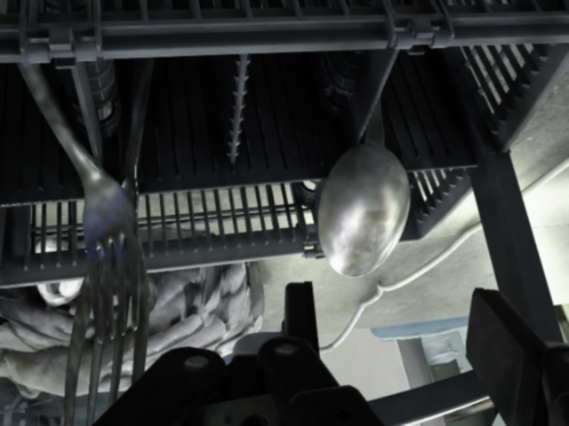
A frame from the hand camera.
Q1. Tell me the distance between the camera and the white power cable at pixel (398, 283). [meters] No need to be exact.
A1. Around 0.67 meters.

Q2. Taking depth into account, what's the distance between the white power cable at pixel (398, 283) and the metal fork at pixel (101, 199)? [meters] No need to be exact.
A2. Around 0.51 meters.

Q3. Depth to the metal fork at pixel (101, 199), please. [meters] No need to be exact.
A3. Around 0.20 meters.

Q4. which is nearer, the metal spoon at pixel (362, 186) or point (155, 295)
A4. The metal spoon at pixel (362, 186).

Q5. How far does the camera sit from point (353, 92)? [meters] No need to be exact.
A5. Around 0.22 meters.

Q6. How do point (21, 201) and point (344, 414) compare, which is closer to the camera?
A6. Point (344, 414).

